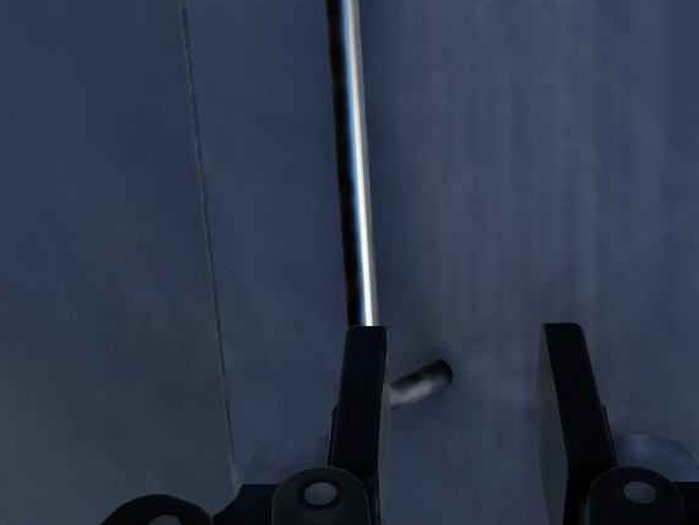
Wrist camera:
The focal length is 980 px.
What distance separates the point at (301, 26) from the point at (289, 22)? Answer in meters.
About 0.004m.
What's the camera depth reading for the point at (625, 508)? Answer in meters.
About 0.117m.
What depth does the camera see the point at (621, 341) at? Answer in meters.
About 0.190m.
